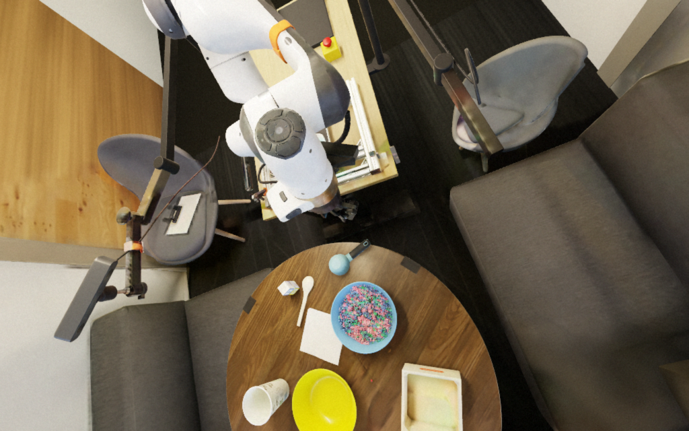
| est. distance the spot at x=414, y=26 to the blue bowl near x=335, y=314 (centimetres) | 68.4 |
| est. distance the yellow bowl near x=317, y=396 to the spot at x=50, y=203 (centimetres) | 194.3 |
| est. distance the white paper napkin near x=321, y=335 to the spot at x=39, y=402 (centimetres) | 151.5 |
